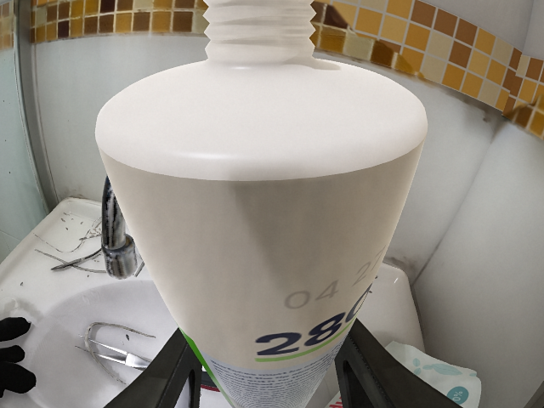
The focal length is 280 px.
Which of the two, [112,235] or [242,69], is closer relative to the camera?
[242,69]

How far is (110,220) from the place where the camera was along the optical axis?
0.13m

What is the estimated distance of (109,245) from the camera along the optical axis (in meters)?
0.13

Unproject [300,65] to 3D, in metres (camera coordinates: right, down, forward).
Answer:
(0.004, -0.017, 0.032)

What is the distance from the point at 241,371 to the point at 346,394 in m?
0.05

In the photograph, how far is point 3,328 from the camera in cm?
19.7

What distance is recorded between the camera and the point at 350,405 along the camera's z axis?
0.07 meters

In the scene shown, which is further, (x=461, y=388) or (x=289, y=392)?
(x=461, y=388)

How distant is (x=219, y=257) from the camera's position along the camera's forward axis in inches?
1.06

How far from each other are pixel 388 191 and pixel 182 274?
2.4cm

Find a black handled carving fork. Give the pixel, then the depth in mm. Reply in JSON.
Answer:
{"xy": [131, 362], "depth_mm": 283}

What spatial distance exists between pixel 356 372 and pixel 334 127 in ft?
0.24

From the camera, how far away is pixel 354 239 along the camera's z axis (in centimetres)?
2.8

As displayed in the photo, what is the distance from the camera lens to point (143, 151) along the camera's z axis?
0.02 meters

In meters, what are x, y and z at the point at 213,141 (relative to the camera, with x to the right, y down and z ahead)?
(-0.005, -0.005, 0.022)

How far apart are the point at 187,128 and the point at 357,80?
0.93 inches

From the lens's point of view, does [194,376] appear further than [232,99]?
Yes

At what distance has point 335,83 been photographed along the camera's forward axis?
3.1cm
